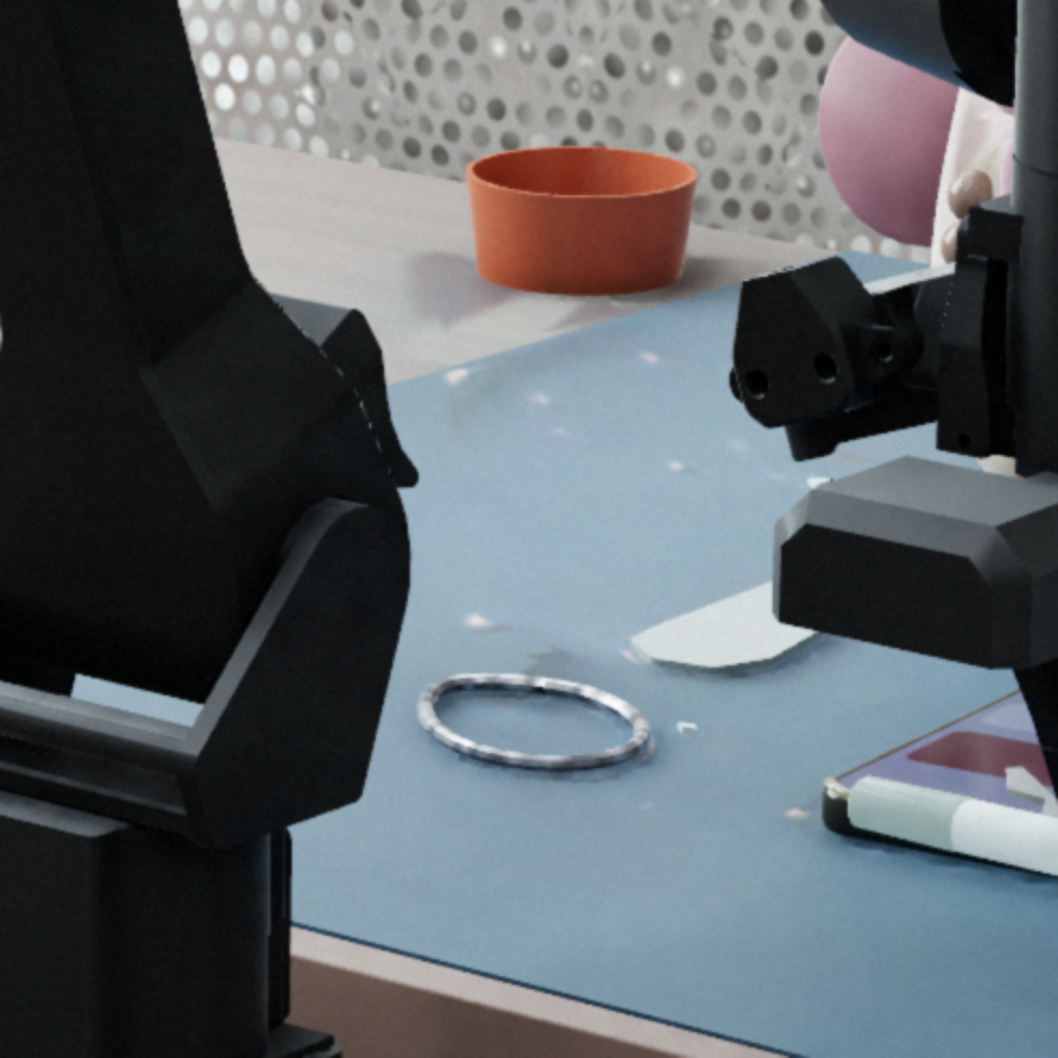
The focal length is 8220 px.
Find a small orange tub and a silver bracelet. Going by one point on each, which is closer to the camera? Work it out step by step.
Small orange tub: at (616, 194), depth ≈ 242.9 cm
Silver bracelet: at (449, 685), depth ≈ 197.2 cm
Depths: 197.2 < 242.9
Closer: silver bracelet
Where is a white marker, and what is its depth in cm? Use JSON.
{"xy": [1050, 838], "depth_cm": 172.1}
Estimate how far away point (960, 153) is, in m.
2.093
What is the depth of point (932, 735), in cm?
191.0
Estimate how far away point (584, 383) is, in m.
2.275
